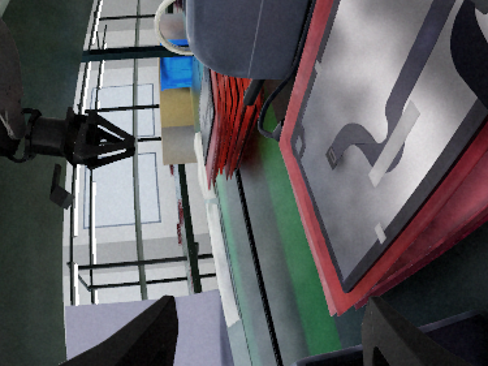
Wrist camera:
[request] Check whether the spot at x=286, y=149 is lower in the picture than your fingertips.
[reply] No
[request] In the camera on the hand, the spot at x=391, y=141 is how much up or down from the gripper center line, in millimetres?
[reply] Up 15 millimetres
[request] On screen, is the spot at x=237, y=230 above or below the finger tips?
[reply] Above
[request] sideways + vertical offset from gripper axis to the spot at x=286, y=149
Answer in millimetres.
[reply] Right 9 millimetres; down 50 millimetres
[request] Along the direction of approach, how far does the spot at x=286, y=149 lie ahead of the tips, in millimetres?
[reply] 270 millimetres
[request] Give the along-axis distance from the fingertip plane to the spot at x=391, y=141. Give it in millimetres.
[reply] 110 millimetres
